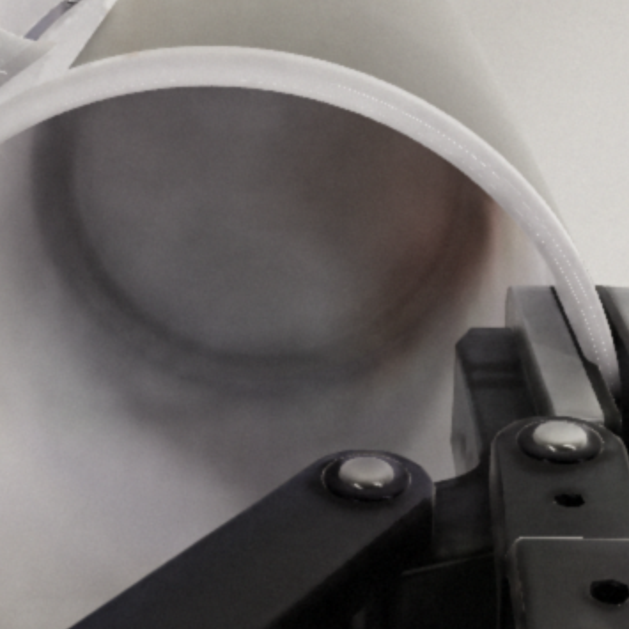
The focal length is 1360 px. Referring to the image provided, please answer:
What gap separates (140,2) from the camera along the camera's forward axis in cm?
16.2

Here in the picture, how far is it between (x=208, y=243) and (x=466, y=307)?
0.047m

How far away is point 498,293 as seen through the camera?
0.213 m

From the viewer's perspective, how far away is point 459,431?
15.3cm

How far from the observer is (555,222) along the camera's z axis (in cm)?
13.9

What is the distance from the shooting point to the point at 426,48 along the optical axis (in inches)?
6.45

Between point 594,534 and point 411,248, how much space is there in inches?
5.25

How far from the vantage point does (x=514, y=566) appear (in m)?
0.100

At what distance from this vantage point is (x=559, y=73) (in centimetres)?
28.5

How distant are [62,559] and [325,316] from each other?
0.077 meters

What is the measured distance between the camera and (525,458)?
121 millimetres

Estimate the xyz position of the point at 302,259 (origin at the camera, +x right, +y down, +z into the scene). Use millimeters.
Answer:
(-2, -10, 241)

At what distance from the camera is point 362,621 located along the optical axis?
0.117 meters

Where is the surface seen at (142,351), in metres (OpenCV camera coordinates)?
(-0.031, 0.007, 0.244)

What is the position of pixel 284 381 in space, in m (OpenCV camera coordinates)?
(-0.005, 0.012, 0.247)

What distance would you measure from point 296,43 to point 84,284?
0.111m
